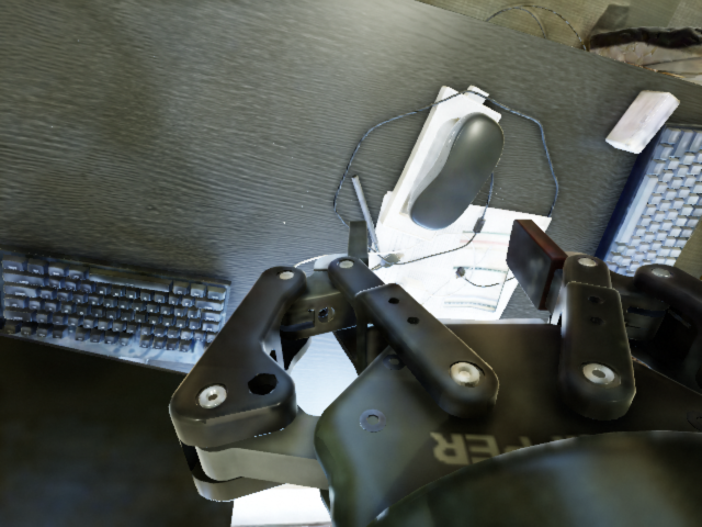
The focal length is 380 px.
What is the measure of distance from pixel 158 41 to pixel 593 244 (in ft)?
2.42

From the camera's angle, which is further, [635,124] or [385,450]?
[635,124]

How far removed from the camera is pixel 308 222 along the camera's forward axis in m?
0.57

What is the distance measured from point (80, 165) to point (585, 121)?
70.4 cm

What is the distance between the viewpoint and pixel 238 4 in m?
0.43

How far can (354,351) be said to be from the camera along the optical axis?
118 millimetres

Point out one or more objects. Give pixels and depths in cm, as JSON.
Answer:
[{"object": "black rounded block", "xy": [471, 159], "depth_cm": 50.3}, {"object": "small box", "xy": [644, 129], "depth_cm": 53.5}, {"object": "dark pen like stick", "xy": [364, 208], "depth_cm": 56.7}]

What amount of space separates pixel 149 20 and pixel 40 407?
0.46 meters

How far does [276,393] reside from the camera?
0.07 metres

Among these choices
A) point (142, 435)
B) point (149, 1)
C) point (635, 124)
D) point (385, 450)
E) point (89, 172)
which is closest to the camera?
point (385, 450)

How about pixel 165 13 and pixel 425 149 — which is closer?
pixel 165 13

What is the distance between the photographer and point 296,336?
120 millimetres

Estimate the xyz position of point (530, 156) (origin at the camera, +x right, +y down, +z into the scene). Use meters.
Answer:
(0.274, -0.163, 0.580)

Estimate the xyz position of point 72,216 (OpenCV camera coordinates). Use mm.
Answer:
(-377, -63, 516)

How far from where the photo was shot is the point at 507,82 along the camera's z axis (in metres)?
0.52

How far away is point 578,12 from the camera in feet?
3.81

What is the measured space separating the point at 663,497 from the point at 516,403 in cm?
4.2

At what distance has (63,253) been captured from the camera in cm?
53.8
